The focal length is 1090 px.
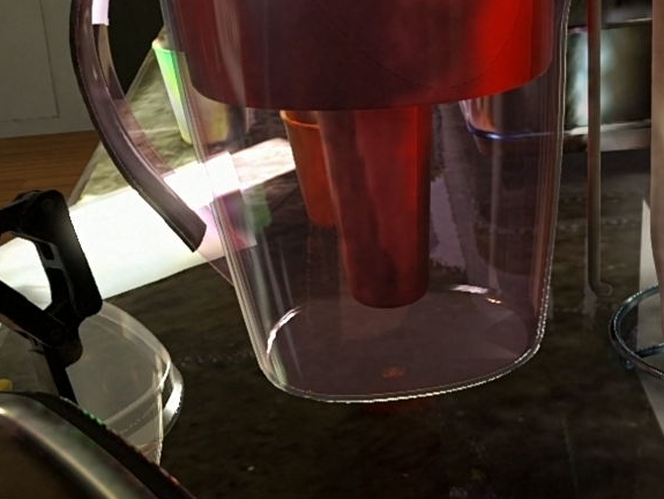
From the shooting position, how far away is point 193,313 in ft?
2.255

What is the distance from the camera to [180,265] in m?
0.745

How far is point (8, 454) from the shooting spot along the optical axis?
0.251 metres

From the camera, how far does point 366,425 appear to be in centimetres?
56.1

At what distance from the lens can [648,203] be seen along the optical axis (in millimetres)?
767

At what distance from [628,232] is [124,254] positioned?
1.137 ft

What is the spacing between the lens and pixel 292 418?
57.3 centimetres

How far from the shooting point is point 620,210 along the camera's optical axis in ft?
2.496

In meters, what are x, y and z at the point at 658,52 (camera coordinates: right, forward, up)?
(0.154, 0.518, 0.093)

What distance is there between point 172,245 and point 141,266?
0.033 m

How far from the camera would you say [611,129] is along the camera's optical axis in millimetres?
795

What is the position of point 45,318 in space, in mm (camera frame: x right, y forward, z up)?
(-125, 480, -30)

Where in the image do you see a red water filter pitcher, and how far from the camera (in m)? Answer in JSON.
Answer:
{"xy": [448, 32], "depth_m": 0.477}

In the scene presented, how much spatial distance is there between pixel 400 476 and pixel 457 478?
2.8 centimetres
